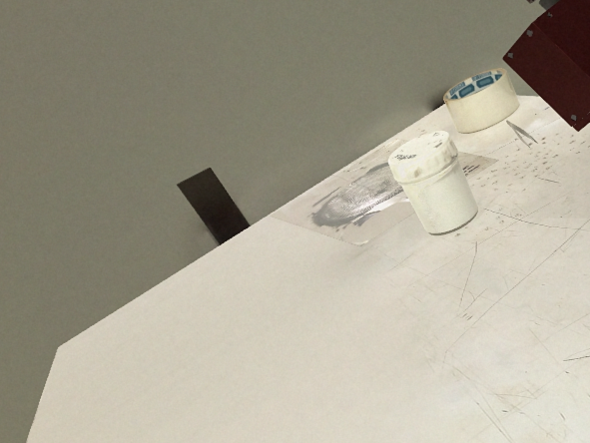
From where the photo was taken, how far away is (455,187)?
0.605m

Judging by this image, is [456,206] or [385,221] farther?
[385,221]

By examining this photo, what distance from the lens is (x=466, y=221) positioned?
616 millimetres

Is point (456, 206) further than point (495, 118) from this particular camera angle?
No

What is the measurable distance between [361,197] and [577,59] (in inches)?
16.91

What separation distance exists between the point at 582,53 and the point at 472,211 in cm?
20.8

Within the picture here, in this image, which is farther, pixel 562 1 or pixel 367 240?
pixel 367 240

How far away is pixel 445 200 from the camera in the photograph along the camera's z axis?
0.606m

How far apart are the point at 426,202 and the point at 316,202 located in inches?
13.27

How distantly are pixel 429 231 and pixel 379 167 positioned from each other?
0.300m

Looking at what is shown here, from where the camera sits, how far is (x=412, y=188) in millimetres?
611

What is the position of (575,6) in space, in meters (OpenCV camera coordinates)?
(0.213, -0.164, 0.465)

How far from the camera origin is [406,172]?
0.601 m

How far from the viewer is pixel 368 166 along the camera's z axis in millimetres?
955

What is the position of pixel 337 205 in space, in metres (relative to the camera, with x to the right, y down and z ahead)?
(0.061, -0.023, 0.872)

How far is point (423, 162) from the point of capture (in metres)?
0.590

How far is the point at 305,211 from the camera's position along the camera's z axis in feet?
3.032
